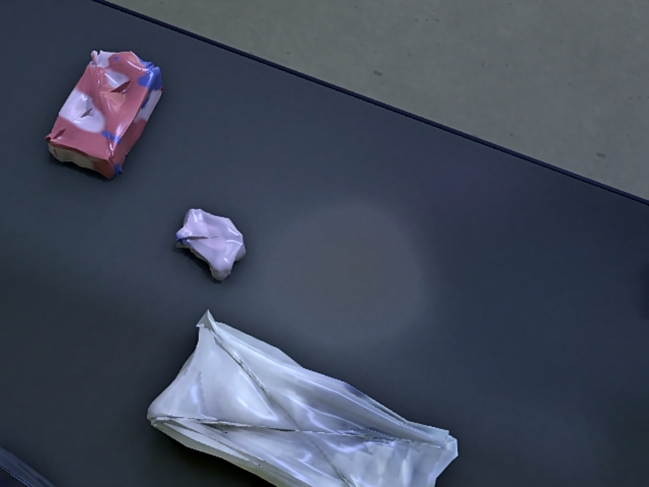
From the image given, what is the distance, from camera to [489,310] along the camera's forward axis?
0.292 metres

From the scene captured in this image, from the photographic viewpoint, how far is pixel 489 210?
12.24 inches

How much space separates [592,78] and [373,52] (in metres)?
0.425

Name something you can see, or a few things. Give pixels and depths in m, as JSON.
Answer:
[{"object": "pink packet", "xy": [115, 94], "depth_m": 0.288}, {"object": "white sachet", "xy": [273, 405], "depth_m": 0.246}]

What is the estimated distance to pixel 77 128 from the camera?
282mm

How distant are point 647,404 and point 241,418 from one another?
20.0 centimetres

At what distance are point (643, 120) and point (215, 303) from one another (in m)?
1.061

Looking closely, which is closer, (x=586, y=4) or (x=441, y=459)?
(x=441, y=459)

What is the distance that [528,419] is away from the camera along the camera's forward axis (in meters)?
0.276

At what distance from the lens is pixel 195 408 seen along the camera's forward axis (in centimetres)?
24.1

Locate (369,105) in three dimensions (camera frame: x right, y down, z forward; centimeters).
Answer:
(2.6, -7.9, 32.5)

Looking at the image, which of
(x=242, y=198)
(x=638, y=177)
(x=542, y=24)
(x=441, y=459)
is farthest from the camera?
(x=542, y=24)

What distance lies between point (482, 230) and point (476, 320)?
49 millimetres

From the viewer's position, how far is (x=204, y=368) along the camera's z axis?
0.246m

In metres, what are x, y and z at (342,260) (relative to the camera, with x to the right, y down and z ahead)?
(0.009, 0.009, 0.293)

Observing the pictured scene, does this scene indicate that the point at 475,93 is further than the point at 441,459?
Yes

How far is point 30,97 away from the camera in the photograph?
1.003 ft

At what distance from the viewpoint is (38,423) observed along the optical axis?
254mm
